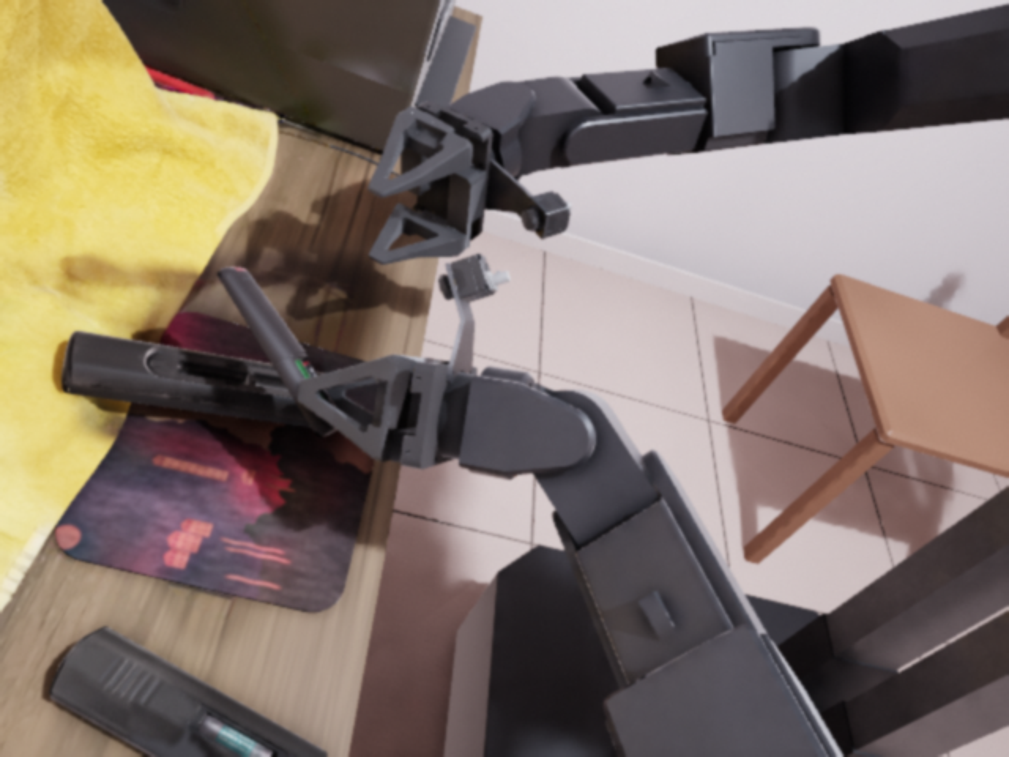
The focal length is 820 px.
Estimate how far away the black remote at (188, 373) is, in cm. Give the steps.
Physical size ≈ 4.4 cm
Opposite edges: (184, 409), (192, 350)
Apparent size = √((192 − 184)² + (409 − 350)²) = 60 px
Depth = focal length × physical size / apparent size = 820 × 4.4 / 60 = 60.1 cm
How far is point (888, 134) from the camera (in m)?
1.852
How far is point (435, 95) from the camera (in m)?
0.950
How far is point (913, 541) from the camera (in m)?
1.898
